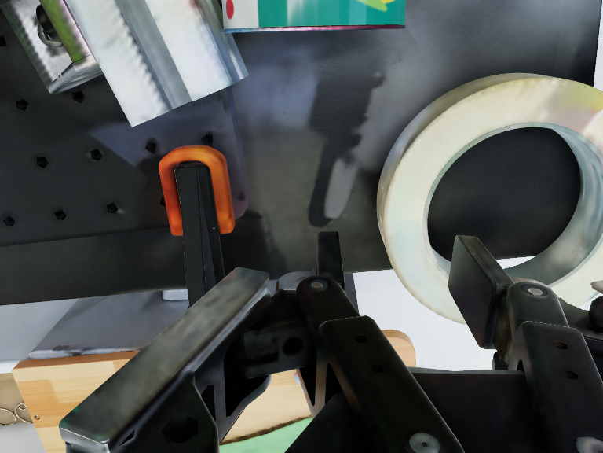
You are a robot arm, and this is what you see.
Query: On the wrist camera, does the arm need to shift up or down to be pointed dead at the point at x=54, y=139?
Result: up
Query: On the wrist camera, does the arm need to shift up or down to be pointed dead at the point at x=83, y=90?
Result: up
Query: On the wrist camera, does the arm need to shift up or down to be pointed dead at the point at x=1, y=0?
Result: up
